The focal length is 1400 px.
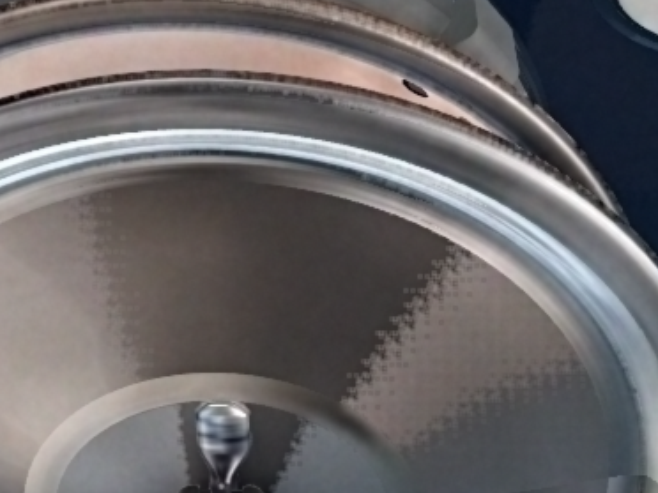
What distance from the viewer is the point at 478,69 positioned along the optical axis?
126 millimetres

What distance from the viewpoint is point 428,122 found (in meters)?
0.11

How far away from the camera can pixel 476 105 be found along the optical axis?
0.421 ft

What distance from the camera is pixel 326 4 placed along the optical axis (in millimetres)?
122

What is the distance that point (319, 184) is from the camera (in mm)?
119

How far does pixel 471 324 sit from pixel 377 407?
0.01 m

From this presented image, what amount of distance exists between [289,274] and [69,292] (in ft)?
0.07

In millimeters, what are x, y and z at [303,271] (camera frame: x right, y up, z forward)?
(-2, -2, 123)

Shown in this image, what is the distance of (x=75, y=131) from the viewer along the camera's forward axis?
11.2 cm

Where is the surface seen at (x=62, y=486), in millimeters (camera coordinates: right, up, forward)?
(-26, -24, 136)

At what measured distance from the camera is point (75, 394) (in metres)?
0.13

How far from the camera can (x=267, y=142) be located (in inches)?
4.50

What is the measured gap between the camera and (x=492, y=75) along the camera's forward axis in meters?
0.13

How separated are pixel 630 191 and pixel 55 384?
0.315ft

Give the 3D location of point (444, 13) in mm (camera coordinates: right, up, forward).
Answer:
(14, 29, 173)
